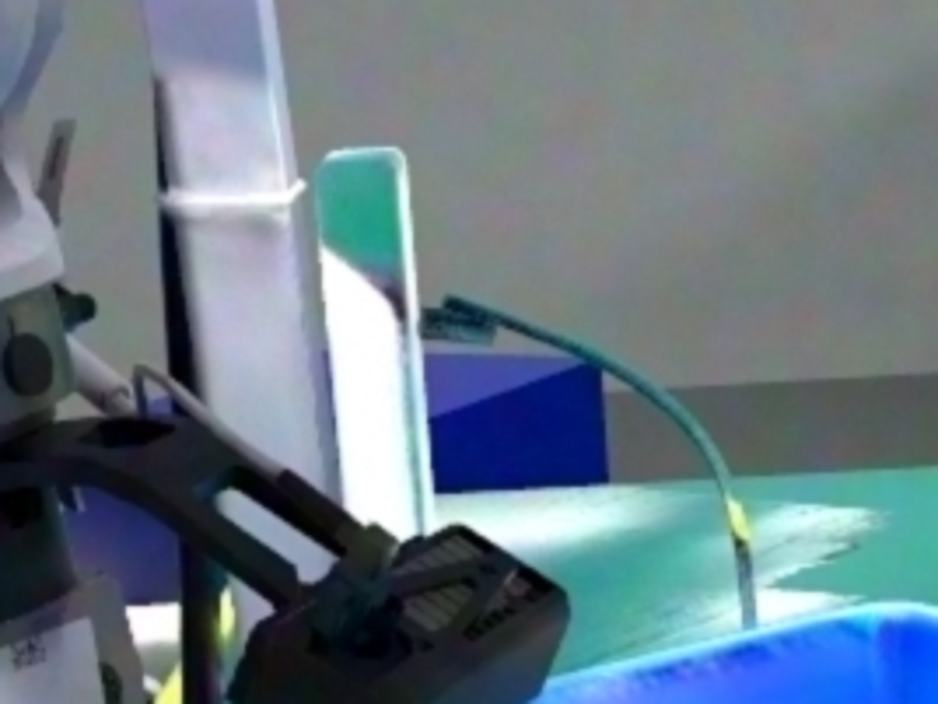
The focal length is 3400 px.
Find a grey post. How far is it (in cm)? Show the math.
Position in the image: (218, 106)
Edge pixels: (161, 276), (412, 256)
Apparent size = √((412 - 161)² + (276 - 256)²) = 252 px
Physical size ≈ 9.2 cm
Depth = focal length × physical size / apparent size = 3400 × 9.2 / 252 = 124.1 cm
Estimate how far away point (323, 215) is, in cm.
118.3
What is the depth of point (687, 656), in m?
1.150
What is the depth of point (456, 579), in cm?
66.7
